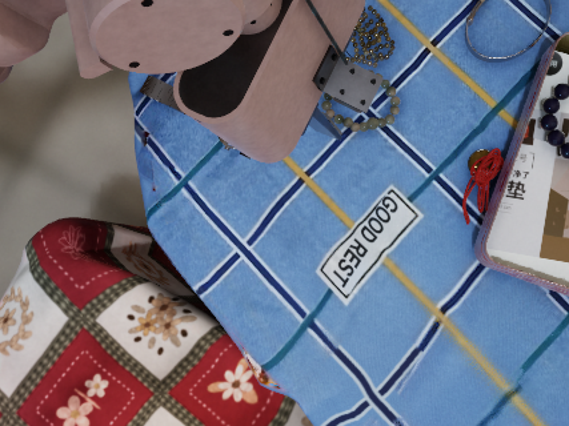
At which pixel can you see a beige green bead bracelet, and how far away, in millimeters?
[339,119], 635 millimeters

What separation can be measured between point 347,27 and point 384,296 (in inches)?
9.49

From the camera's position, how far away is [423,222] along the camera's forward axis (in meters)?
0.626

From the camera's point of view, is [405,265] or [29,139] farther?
[29,139]

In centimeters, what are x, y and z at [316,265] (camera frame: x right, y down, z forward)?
(2.8, 4.6, 63.4)

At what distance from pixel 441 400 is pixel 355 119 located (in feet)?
0.834

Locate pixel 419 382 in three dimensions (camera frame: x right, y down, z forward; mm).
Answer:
(114, 144, 610)

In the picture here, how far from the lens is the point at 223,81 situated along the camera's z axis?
1.394 ft

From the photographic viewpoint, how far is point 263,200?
0.648m

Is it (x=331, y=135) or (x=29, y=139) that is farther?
(x=29, y=139)

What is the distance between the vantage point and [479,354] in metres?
0.607

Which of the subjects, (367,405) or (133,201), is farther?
(133,201)

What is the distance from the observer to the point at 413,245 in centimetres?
62.5

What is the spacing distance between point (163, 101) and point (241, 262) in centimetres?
16.6

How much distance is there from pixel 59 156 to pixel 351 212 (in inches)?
33.20

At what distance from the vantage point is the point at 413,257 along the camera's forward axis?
62.4 centimetres

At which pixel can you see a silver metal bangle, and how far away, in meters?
[548, 13], 0.627 meters

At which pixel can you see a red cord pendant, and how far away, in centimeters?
(480, 163), 62.0 centimeters

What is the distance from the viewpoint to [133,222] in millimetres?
1290

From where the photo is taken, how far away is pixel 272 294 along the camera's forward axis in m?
0.636
